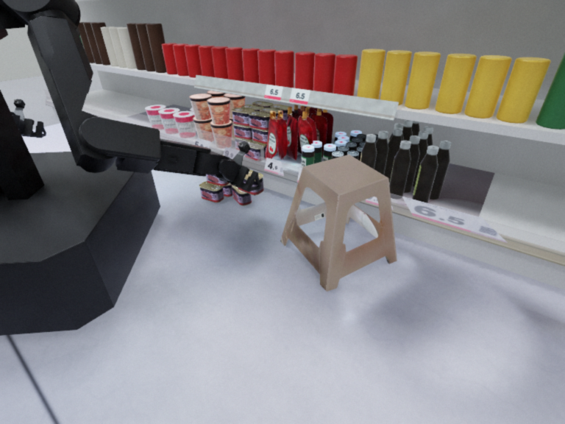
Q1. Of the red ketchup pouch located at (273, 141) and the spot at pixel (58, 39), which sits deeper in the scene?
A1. the red ketchup pouch located at (273, 141)

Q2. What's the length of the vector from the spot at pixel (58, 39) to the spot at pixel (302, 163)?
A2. 791 mm

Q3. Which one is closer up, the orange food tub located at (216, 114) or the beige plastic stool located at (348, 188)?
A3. the beige plastic stool

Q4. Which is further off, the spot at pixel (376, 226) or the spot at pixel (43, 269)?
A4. the spot at pixel (376, 226)

